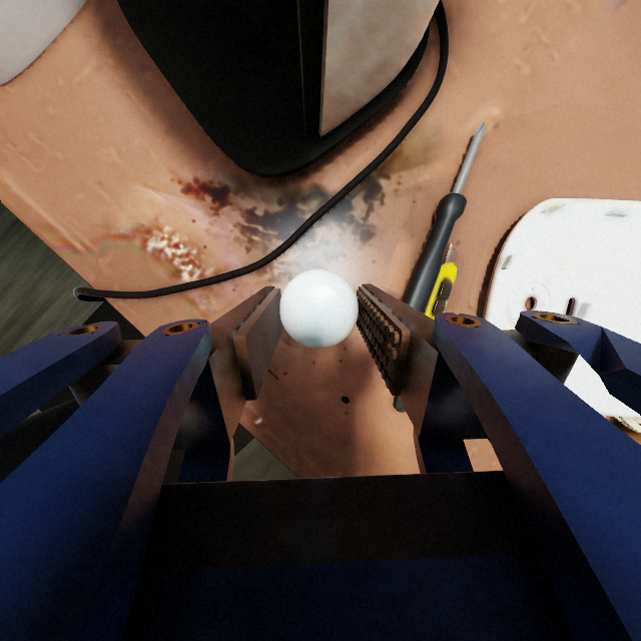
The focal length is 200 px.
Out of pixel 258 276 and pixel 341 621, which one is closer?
pixel 341 621

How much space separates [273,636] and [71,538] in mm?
12

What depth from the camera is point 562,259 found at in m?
0.178

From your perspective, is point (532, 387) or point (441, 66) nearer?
point (532, 387)

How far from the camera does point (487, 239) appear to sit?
0.597ft

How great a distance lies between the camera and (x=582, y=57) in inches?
6.61

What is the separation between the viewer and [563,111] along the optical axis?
0.564ft

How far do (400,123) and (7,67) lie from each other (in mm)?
306

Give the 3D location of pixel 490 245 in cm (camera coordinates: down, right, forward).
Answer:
(-6.8, 15.4, 18.3)

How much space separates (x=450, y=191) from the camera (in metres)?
0.177

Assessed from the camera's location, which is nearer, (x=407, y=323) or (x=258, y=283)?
(x=407, y=323)

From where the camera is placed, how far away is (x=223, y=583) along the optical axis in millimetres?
13

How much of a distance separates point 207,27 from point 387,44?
131 mm

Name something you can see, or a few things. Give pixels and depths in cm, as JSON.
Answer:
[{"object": "black power cord", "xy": [312, 218], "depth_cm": 17.0}, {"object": "white knob", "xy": [332, 314], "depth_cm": 8.9}, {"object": "black screwdriver handle", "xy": [430, 272], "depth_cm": 16.4}, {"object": "metal screwdriver shaft", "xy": [482, 127], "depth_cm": 16.1}]

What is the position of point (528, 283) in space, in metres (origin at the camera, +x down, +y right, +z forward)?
(-0.032, 0.185, 0.179)

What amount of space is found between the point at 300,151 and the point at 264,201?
0.047 m

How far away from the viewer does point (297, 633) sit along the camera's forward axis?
1.1 centimetres

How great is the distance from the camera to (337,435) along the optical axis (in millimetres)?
199
